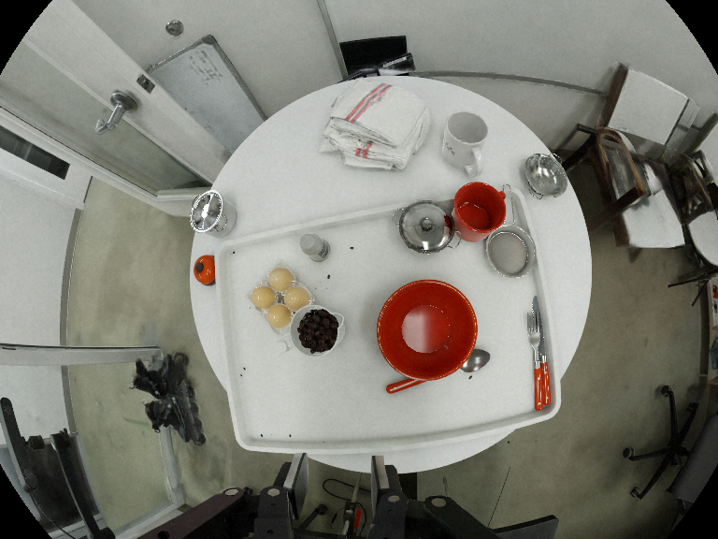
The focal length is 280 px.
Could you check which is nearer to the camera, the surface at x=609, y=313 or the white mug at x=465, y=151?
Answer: white mug at x=465, y=151
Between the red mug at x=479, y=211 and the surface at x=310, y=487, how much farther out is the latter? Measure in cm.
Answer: 61.3
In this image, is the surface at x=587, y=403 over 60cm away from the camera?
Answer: Yep
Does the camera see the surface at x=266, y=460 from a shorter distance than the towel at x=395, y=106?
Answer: Nope
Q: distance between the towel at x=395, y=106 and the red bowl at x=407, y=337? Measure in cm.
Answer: 44.5
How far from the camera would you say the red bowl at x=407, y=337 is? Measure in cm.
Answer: 48.1
